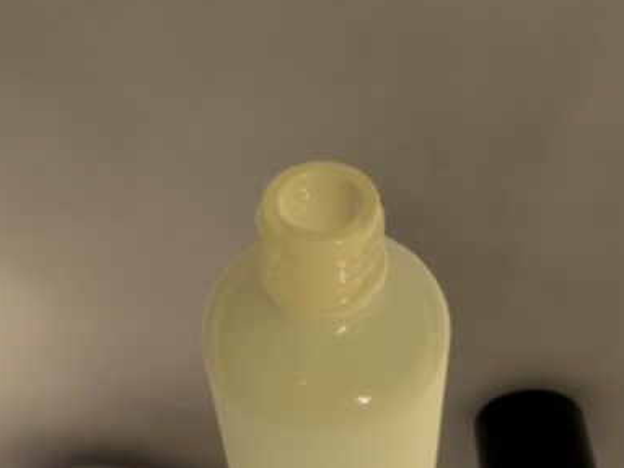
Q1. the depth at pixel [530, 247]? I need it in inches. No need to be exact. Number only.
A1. 6

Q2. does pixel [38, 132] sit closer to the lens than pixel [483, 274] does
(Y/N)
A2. Y

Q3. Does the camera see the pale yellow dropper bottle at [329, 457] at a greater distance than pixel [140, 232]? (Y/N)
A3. N

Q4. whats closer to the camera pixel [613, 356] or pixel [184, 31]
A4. pixel [184, 31]

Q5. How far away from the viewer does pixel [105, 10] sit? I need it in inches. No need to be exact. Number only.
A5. 5

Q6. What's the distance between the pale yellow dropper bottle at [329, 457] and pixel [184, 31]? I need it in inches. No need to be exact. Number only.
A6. 3

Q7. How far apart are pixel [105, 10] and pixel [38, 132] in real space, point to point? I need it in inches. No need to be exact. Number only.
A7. 1

